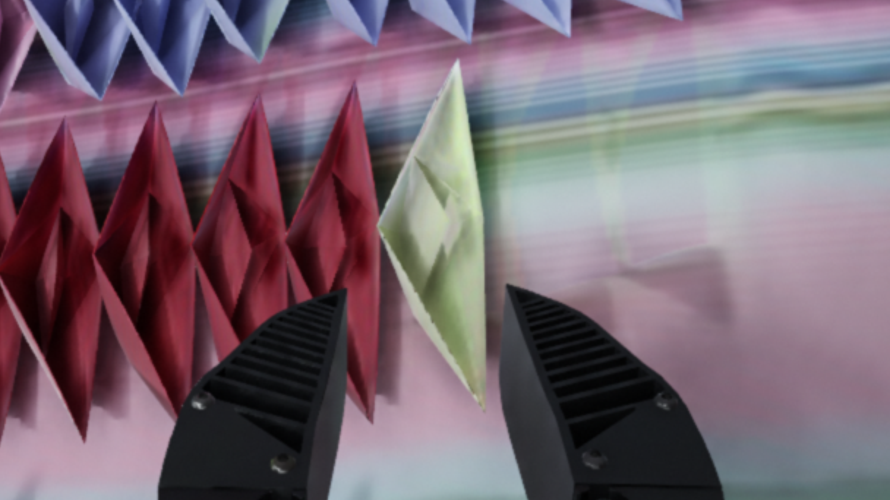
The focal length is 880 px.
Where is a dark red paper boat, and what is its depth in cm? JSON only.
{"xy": [158, 309], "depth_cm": 25.9}
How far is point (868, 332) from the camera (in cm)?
21.9
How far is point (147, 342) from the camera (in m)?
0.26
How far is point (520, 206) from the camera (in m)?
0.25
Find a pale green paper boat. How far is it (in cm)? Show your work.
Position in the image: (426, 237)
Edge pixels: (383, 239), (482, 235)
Span in pixels = sqrt((482 - 383)^2 + (239 - 235)^2) = 99 px
Real span: about 2.7 cm
Depth = focal length * real span / span in pixels = 880 * 2.7 / 99 = 24.0 cm
